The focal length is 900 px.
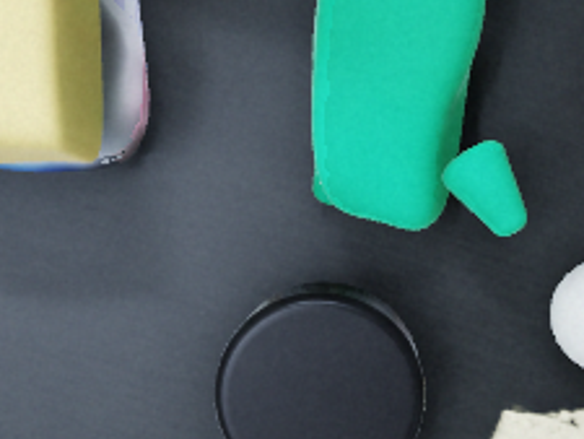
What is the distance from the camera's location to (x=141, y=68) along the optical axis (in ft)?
1.043

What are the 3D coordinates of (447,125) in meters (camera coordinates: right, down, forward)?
(0.049, -0.029, 0.280)

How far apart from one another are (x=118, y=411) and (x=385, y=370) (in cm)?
10.7

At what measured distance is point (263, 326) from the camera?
0.299 meters

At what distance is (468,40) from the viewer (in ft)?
0.856

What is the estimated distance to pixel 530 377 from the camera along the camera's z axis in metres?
0.324

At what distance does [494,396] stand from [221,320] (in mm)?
104

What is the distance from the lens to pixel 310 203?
323 mm

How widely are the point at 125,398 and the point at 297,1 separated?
0.158 m

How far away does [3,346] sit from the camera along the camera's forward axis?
34.4 centimetres

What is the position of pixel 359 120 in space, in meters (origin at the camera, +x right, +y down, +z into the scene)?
(0.021, -0.029, 0.268)

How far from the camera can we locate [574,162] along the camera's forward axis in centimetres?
31.0

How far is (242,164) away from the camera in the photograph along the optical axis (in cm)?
32.4

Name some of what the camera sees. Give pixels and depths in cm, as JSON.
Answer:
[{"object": "black puck", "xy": [304, 362], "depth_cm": 29.9}, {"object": "green toy creature", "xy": [426, 35], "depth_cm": 25.9}]

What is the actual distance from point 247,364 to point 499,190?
0.334 feet

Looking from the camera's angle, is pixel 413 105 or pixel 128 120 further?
pixel 128 120
